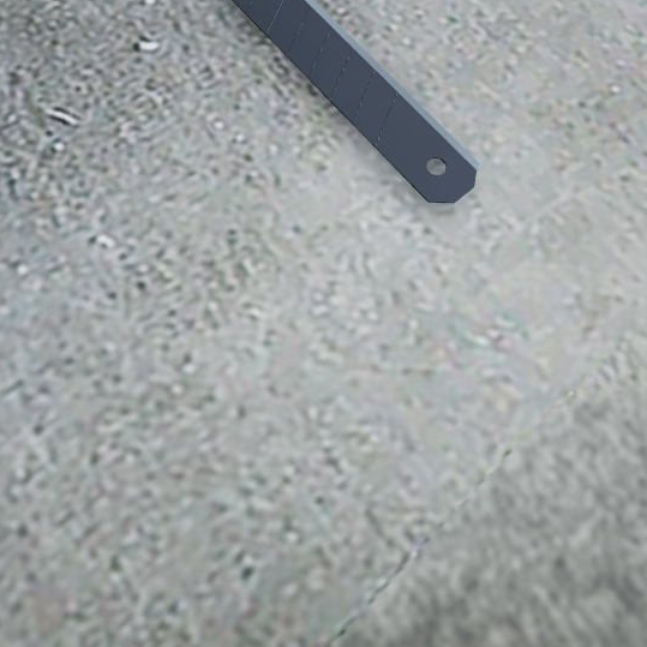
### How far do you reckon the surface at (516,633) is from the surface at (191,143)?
approximately 138 mm

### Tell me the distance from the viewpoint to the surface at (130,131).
approximately 150 mm

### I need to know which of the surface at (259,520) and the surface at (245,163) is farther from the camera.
the surface at (245,163)

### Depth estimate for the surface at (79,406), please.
approximately 131 mm

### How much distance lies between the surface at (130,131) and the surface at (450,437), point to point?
approximately 113 mm

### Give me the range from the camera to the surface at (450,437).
approximately 132 mm

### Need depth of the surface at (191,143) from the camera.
approximately 149 mm

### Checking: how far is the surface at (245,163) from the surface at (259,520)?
approximately 88 mm

